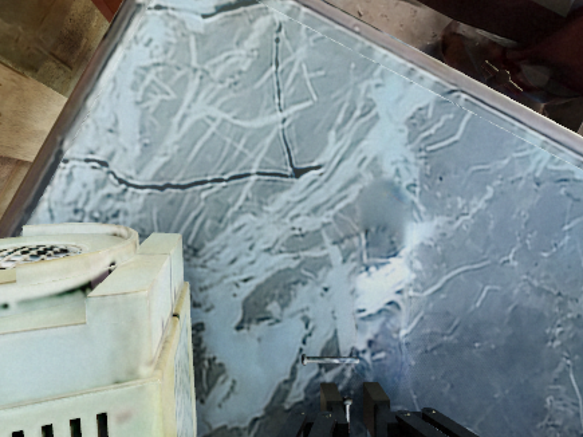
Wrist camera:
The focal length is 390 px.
> Can you tell if pixel (75,378) is closer to the camera than pixel (530,16)?
Yes.
> What's the distance from my viewpoint to pixel (89,290)? Answer in a sentence.
In camera coordinates, pixel (89,290) has a depth of 10.1cm.
> Pixel (550,87) is how far from the camera? Answer in a sentence.
The estimated depth of pixel (550,87) from the camera is 51.0cm.
> I'm wondering how far pixel (552,98) is from pixel (89,290). Answer in a sentence.
The straight-line distance between pixel (89,290) and pixel (552,98) is 58.6cm.
